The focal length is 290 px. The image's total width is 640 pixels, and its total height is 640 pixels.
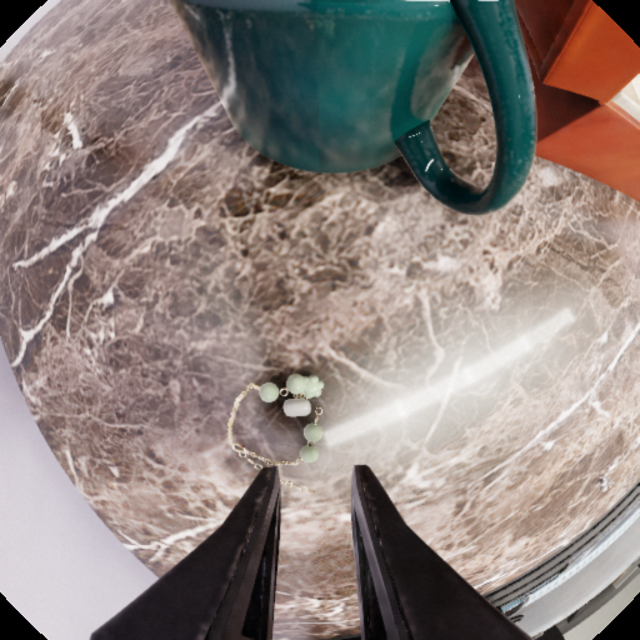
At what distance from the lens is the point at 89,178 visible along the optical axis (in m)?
0.102

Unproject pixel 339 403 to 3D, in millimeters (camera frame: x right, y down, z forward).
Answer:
(8, 35, 117)

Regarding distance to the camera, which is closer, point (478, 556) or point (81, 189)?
point (81, 189)

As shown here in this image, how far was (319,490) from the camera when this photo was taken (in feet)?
0.410

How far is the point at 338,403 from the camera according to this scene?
117mm

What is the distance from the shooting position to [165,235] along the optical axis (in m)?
0.107

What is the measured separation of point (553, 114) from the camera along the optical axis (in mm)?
69

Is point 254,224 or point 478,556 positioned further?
point 478,556

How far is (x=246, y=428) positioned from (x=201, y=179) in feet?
0.357

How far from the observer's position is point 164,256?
0.108 meters

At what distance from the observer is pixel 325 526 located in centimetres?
13.0

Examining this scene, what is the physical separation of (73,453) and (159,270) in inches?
5.73

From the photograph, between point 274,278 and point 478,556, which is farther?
point 478,556

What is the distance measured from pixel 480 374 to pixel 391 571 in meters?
0.097

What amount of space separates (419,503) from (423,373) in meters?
0.077

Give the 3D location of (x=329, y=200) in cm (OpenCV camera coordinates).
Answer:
(0.4, -4.6, 10.5)

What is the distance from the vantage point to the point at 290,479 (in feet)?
0.407

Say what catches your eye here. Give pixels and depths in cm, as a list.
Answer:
- green bead bracelet [299,406]: 11.1 cm
- dark green mug [365,106]: 5.6 cm
